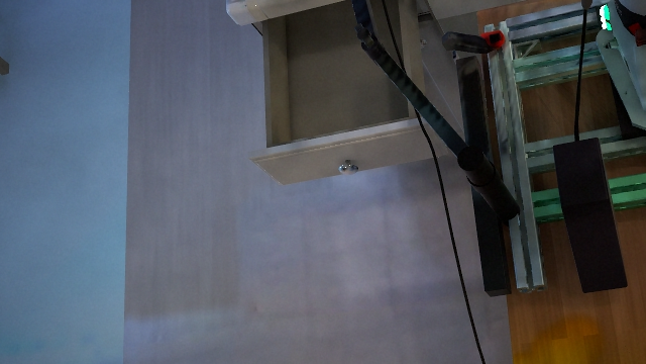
1. Compute the depth of the spot at 84,120 in camera coordinates.
approx. 2.97 m
2. whether the spot at 356,43 is farther from the viewer than the spot at 194,242
Answer yes or no.
no
3. What's the distance to the spot at 44,39 from the camera position?
approx. 3.14 m
4. So how far is the spot at 356,43 from the spot at 44,39?
approx. 1.61 m
